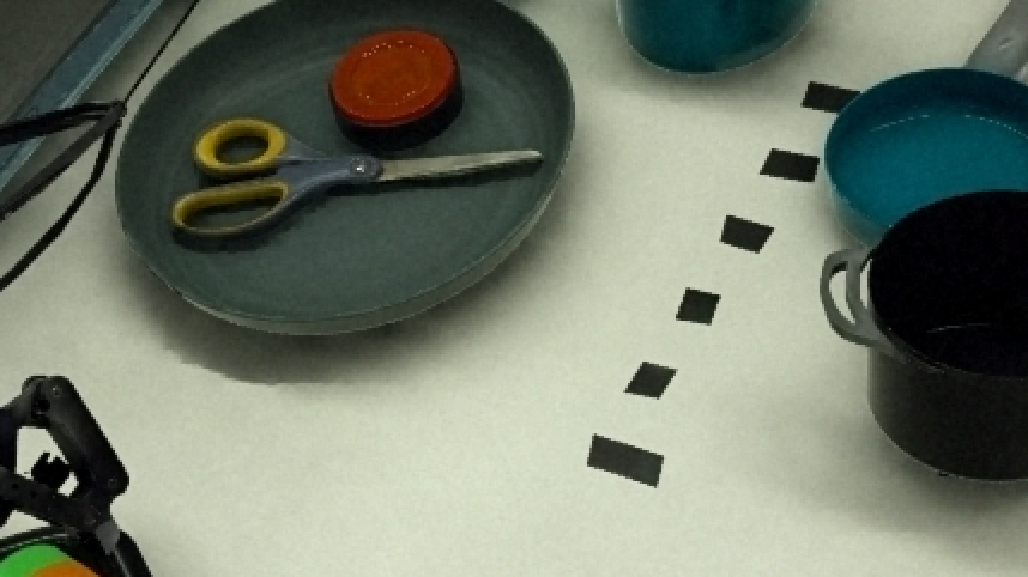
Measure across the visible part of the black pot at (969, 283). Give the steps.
Physical span: about 12.9 cm
Edges: (964, 194), (964, 478)
Span in the image = 478 - 194 = 284 px
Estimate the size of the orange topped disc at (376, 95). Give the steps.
Physical span: about 7.2 cm
Edges: (330, 107), (459, 75)
Span in the image = sqrt((459 - 330)^2 + (107 - 75)^2) = 133 px
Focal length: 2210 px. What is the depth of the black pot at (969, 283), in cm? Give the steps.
Distance from the camera = focal length * physical span / span in the image = 2210 * 12.9 / 284 = 100.4 cm
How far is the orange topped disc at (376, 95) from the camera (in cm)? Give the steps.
Distance from the camera = focal length * physical span / span in the image = 2210 * 7.2 / 133 = 119.6 cm
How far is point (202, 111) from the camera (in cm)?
125.8
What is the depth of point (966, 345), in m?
1.03
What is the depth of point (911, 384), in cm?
95.4
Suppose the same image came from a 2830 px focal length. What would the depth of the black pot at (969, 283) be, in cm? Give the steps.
Distance from the camera = focal length * physical span / span in the image = 2830 * 12.9 / 284 = 128.5 cm
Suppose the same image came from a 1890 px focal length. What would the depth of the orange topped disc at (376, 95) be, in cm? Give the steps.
Distance from the camera = focal length * physical span / span in the image = 1890 * 7.2 / 133 = 102.3 cm
